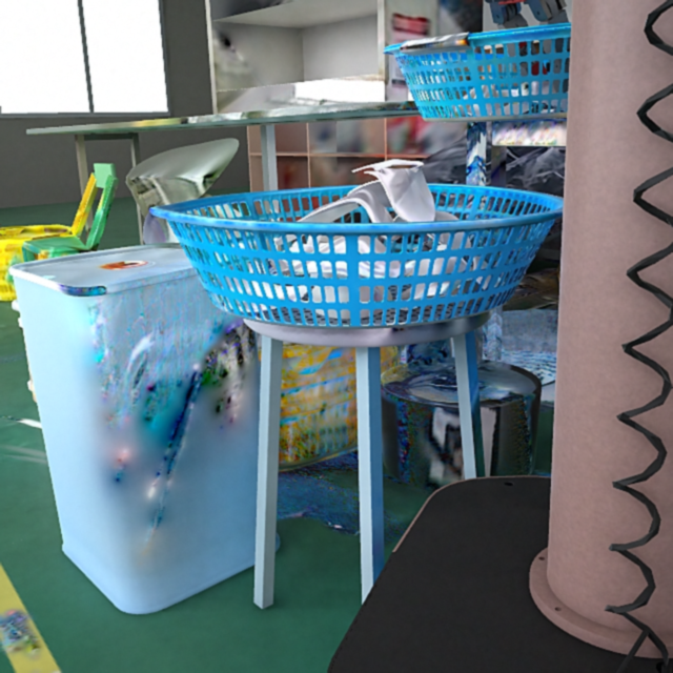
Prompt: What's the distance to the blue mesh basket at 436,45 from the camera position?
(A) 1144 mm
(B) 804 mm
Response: A

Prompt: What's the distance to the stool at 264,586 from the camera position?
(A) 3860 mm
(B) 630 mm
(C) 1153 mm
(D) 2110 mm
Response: C

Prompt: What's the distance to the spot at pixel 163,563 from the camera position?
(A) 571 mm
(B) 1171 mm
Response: B

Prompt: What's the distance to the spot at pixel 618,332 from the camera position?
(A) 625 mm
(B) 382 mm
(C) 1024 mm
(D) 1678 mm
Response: A

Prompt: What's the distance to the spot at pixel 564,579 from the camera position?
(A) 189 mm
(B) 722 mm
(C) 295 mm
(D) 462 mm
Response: B

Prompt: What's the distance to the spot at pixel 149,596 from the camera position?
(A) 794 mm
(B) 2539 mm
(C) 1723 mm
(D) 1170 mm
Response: D

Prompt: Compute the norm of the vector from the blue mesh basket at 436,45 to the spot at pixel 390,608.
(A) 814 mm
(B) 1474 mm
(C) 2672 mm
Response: A

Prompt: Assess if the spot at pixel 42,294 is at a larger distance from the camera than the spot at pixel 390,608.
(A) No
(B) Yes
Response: B

